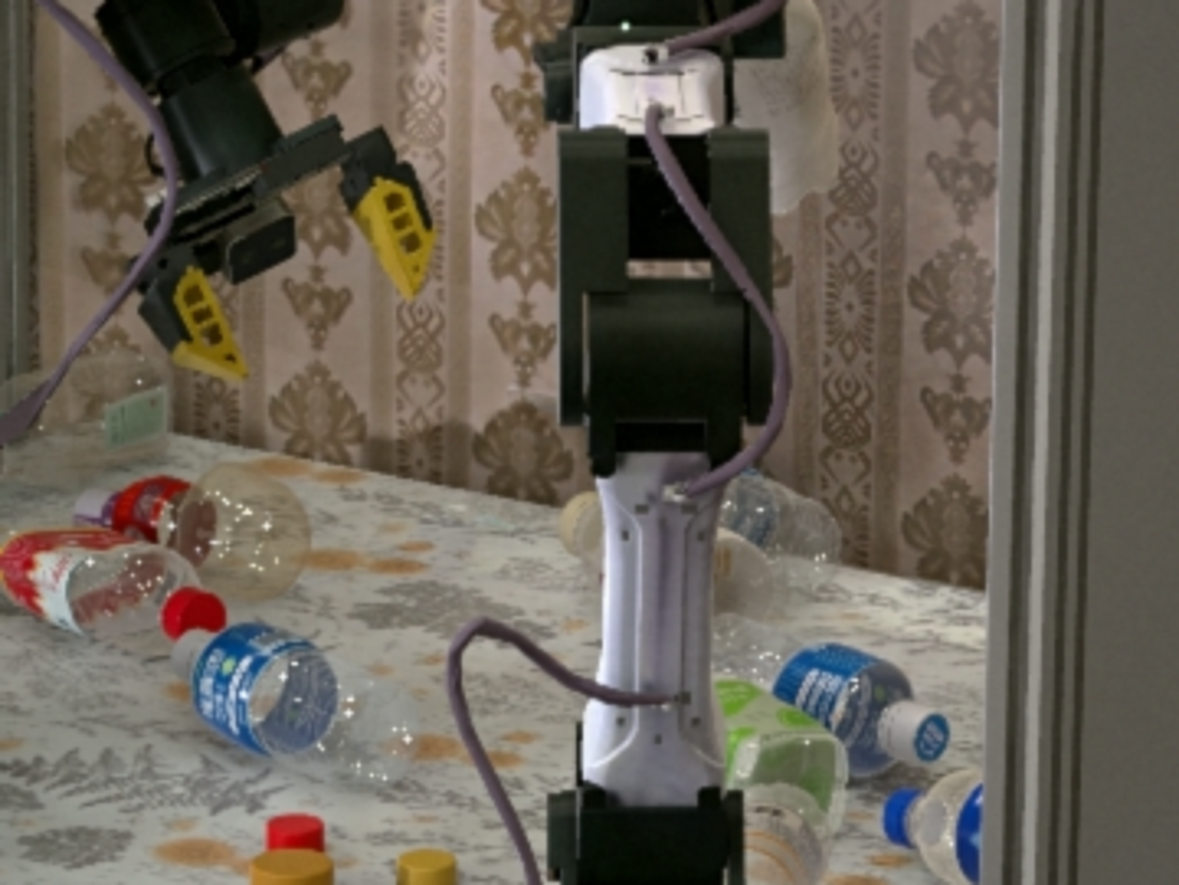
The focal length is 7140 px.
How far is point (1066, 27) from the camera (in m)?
2.68
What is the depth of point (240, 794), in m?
3.62
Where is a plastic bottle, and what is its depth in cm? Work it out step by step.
Pixel: (374, 739)
Opposite edges: (278, 761), (333, 652)
Size in the image = √((333 − 278)² + (761 − 652)²) = 122 px
Real size ≈ 6.2 cm
Distance = focal length × real size ÷ size in the image = 7140 × 6.2 ÷ 122 = 362.9 cm
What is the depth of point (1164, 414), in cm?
282.1
